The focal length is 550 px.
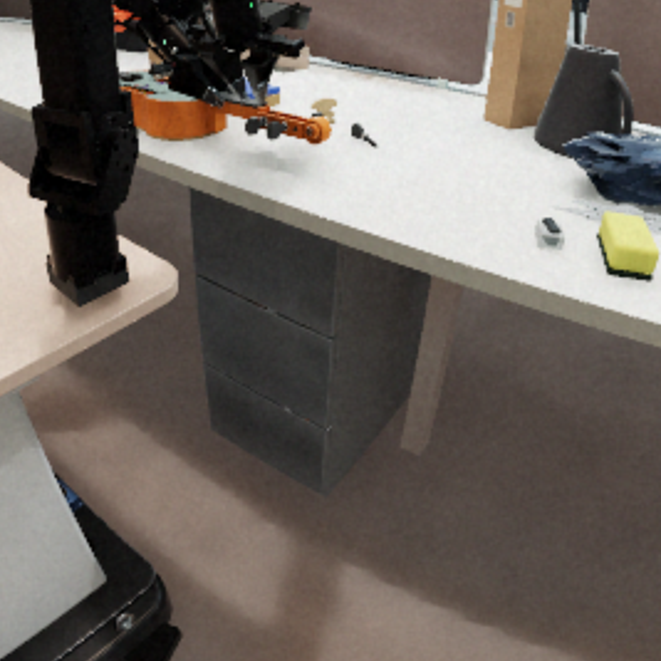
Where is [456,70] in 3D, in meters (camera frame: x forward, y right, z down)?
(1.081, 0.282, -0.560)

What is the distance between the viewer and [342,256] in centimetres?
76.3

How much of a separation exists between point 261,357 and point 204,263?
192 millimetres

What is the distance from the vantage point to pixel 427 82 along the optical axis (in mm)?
1167

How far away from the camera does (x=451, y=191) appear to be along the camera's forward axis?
2.112 feet

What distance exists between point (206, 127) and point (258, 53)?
0.210m

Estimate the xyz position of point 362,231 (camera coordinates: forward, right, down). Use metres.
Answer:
(0.554, 0.033, -0.101)

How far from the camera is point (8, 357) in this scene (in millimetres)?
381

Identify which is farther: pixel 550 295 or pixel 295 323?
pixel 295 323

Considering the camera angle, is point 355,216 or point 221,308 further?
point 221,308

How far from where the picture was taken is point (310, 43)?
4.064 feet

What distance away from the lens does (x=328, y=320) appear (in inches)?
32.59

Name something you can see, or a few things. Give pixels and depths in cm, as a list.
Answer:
- sponge (620, 236): 48.8 cm
- brown cardboard box (538, 33): 78.4 cm
- blue bag (622, 181): 60.3 cm

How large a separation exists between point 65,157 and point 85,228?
0.058 meters

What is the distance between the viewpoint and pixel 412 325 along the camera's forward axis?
3.835 feet

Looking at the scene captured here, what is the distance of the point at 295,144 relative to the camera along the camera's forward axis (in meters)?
0.752

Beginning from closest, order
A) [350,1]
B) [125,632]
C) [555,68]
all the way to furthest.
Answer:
[125,632] → [555,68] → [350,1]

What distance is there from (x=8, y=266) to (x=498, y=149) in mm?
695
